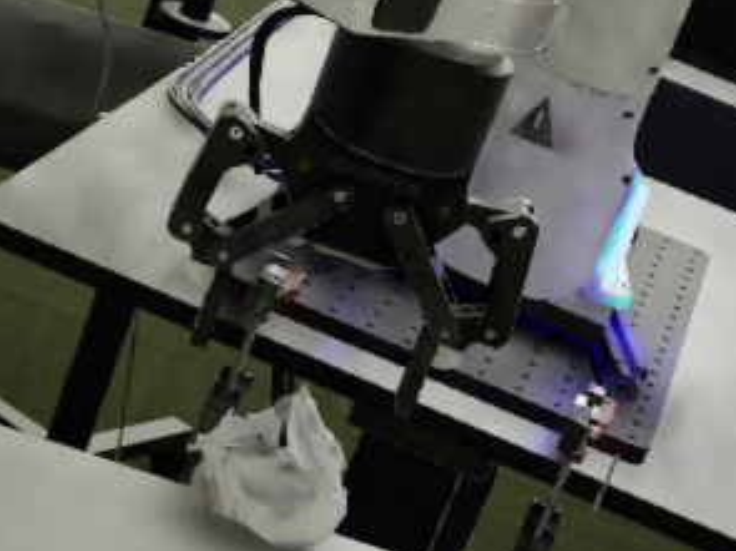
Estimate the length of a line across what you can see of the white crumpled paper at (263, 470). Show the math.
Real size ≈ 5.8 cm
Edges: (246, 419), (289, 548)
Size in the image = √((289 - 246)² + (548 - 419)²) = 136 px
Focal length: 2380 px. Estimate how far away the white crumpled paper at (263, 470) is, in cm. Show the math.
Distance from the camera = focal length · real size / size in the image = 2380 · 5.8 / 136 = 101.5 cm
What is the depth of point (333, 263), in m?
1.55
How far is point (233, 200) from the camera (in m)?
1.66
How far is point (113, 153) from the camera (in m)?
1.66
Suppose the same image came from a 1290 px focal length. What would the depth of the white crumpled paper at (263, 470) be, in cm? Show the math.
Distance from the camera = focal length · real size / size in the image = 1290 · 5.8 / 136 = 55.0 cm
